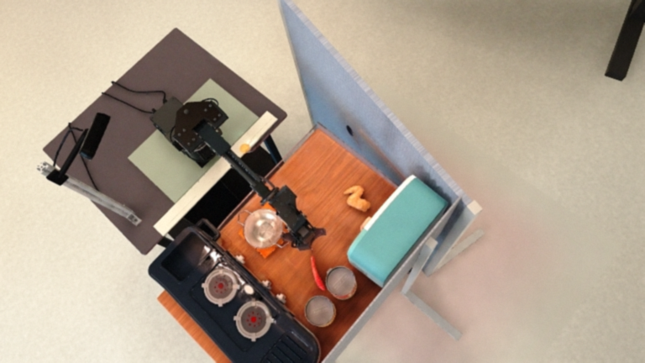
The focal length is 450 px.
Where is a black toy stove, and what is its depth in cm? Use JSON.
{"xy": [249, 322], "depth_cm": 101.7}
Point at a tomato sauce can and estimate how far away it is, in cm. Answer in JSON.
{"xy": [342, 277], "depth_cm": 100.2}
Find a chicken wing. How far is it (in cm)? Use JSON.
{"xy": [357, 189], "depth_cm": 112.9}
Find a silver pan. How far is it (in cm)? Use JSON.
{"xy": [263, 232], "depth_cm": 112.6}
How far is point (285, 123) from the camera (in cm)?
200.2
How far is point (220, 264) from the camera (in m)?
1.076
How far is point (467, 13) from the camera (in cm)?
209.6
